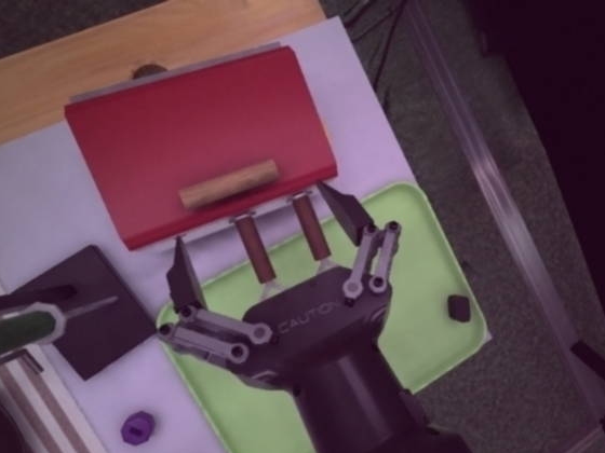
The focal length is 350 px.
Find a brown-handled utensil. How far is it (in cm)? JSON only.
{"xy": [260, 266], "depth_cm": 34.5}
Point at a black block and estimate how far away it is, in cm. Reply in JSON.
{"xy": [460, 312], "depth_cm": 46.4}
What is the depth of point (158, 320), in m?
0.39
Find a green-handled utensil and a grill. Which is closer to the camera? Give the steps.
Green-handled utensil: pixel (38, 315), depth ≈ 22.6 cm
Grill: pixel (169, 188), depth ≈ 29.7 cm
Depths: 22.6 < 29.7
Closer to the camera: green-handled utensil
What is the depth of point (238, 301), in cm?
42.6
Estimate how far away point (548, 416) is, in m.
1.27
